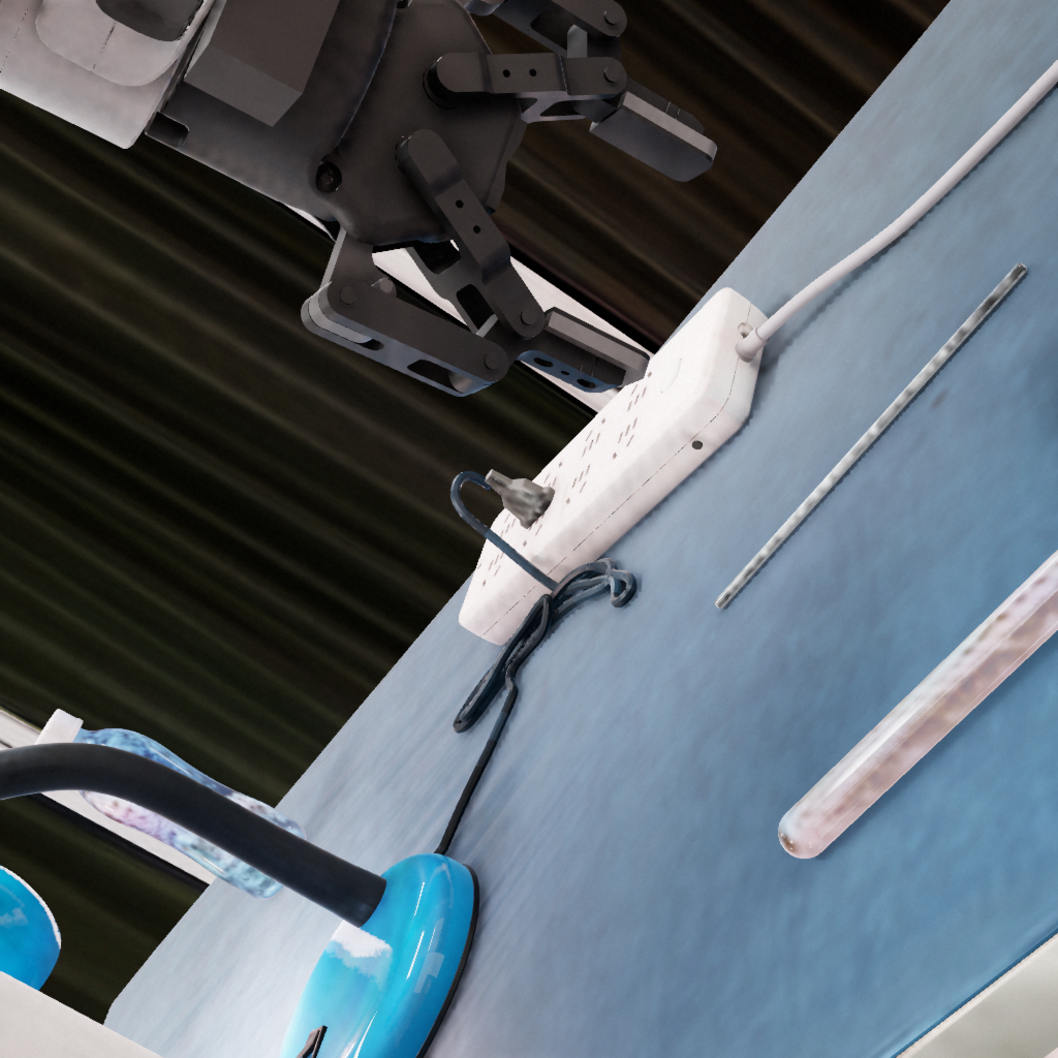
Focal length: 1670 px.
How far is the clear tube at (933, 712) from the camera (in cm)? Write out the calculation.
Actual size ≈ 1.5 cm
Endpoints: (912, 690), (951, 730)
Size in the image = √((951 − 912)² + (730 − 690)²) = 56 px
Depth = focal length × actual size ÷ size in the image = 1670 × 1.5 ÷ 56 = 44.7 cm
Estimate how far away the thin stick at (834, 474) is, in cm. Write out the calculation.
Actual size ≈ 17.6 cm
Endpoints: (716, 606), (1023, 265)
Size in the image = √((1023 − 716)² + (606 − 265)²) = 459 px
Depth = focal length × actual size ÷ size in the image = 1670 × 17.6 ÷ 459 = 64.0 cm
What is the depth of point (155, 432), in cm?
123.7
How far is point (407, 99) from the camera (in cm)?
49.6
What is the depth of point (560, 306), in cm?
116.1
